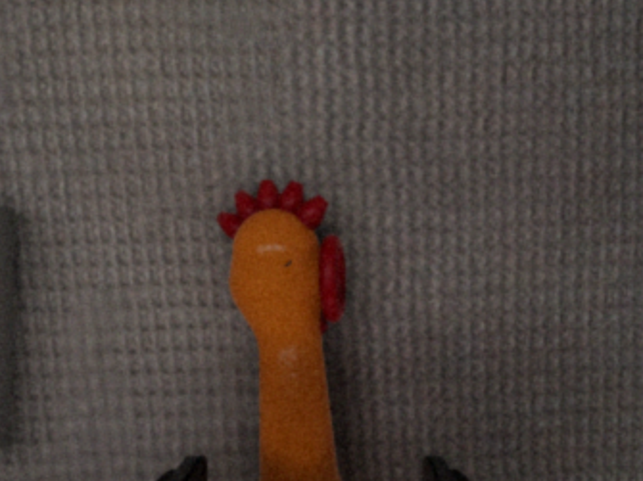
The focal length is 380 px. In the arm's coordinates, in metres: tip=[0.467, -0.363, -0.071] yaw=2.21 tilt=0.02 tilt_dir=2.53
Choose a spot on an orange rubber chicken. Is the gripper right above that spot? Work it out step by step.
Orange rubber chicken: pixel (279, 297)
Where the gripper would land: (316, 465)
Error right in the picture ≈ -0.015 m
Error up in the picture ≈ 0.071 m
Picture right, in the arm's axes = (cos(yaw), sin(yaw)) = (cos(2.21), sin(2.21)) = (-0.597, 0.803)
Picture up, in the arm's axes = (-sin(yaw), cos(yaw)) = (-0.803, -0.597)
Move = error right × picture right + error up × picture up = -0.015 × (-0.597, 0.803) + 0.071 × (-0.803, -0.597) = (-0.048, -0.054) m
Goal = tip + move = (0.467, -0.363) + (-0.048, -0.054) = (0.419, -0.417) m
Distance to move = √((-0.048)² + (-0.054)²) = 0.072 m
Lined up (within 0.02 m)? 0.072 ≥ 0.02, so no
